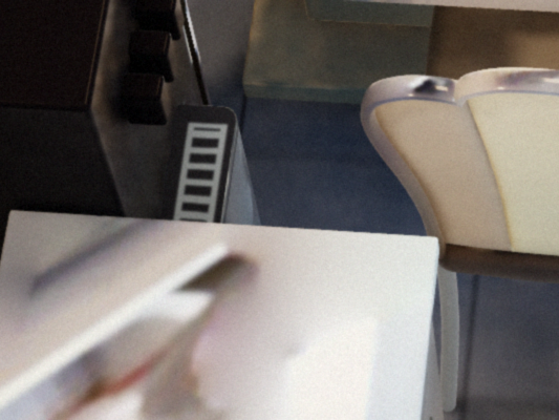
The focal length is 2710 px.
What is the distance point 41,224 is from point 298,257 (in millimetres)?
319

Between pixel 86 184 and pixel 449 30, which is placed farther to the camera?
pixel 449 30

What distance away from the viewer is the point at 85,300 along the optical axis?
3.23 metres

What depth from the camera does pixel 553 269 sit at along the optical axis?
145.21 inches

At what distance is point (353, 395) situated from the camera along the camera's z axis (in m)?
3.14

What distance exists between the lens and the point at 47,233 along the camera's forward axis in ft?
10.76

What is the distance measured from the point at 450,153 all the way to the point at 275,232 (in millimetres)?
280

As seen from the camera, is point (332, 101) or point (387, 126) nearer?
point (387, 126)

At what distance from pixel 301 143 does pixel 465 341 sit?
437 millimetres

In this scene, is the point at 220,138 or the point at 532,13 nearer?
the point at 220,138

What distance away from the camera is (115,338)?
3.20 m

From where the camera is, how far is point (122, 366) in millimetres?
3186

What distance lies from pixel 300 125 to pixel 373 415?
126.2 cm

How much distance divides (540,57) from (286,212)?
0.61 m

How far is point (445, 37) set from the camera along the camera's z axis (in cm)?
385.0

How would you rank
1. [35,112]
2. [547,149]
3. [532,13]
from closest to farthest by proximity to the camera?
[35,112] → [547,149] → [532,13]

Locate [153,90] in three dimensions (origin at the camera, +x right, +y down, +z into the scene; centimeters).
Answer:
(-15.0, -14.1, 321.7)

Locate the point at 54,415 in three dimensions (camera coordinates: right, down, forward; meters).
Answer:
(-0.264, 0.240, 3.166)

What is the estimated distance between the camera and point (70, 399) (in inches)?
124.94

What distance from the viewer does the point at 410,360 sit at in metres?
3.15

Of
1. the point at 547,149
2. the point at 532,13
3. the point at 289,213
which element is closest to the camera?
the point at 547,149

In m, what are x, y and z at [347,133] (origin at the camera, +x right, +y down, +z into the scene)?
(0.109, -0.121, 4.314)

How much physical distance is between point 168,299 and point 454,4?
65.5 centimetres
